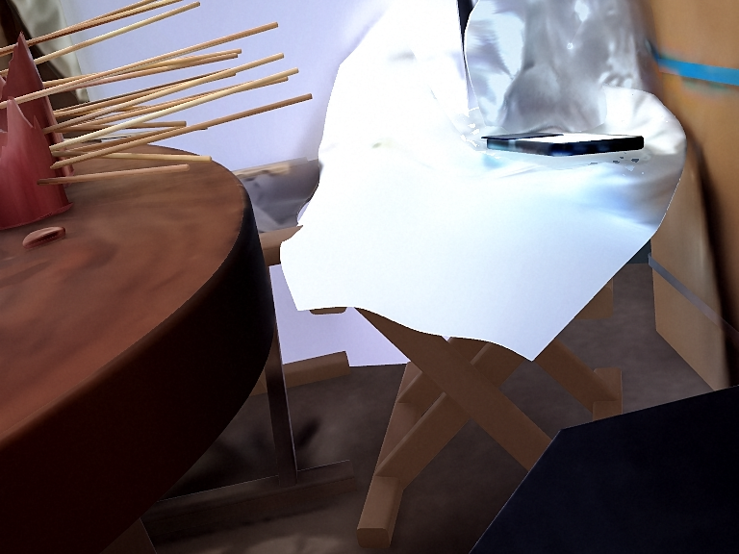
> what is distance of the spot at pixel (x=42, y=201) to the camera
I need it in centimeters. Just the number.
38.2
> The white plastic sack @ (x=407, y=207) or the meat slice @ (x=54, y=233): which one is farther away from the camera?
white plastic sack
> Tell me the distance from the viewpoint to the phone @ (x=566, y=141). I need it in centimeters. Just the number.
67.7
> Need to know the nearer one: the spot at pixel (x=472, y=247) or the spot at pixel (x=222, y=491).
spot at pixel (x=472, y=247)
> From the camera's point of view, is the spot at pixel (x=430, y=265) more than 95 centimeters away? Return a boolean.
false
> Compare the depth of the spot at pixel (x=152, y=550) and the spot at pixel (x=350, y=221); which is closer to the camera?
spot at pixel (x=152, y=550)
> does the spot at pixel (x=527, y=478) exceed 80 centimeters in distance from the camera
Return a boolean.
false
> what's the real distance the white plastic sack @ (x=407, y=207) to the phone @ (x=566, y=141)
I need it in centimeters. Just the number.
14.1
